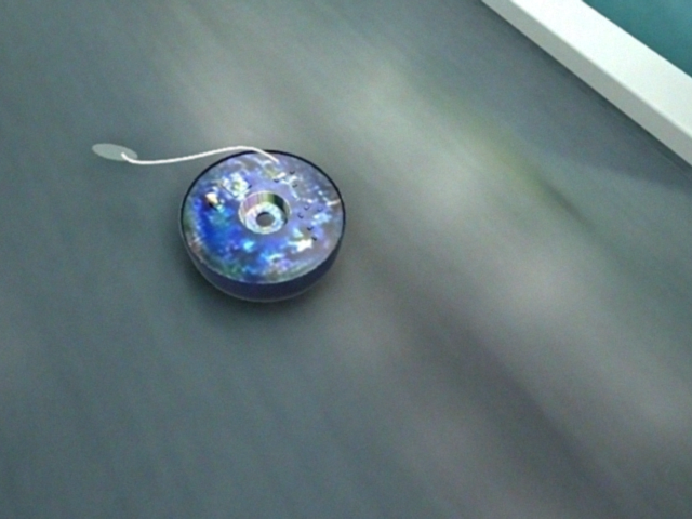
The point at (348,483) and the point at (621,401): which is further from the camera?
the point at (621,401)

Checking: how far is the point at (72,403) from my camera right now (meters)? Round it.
0.14m

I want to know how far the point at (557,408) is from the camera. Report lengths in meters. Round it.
0.16m

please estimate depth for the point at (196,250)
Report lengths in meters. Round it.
0.15m

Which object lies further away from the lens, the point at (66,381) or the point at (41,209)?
the point at (41,209)

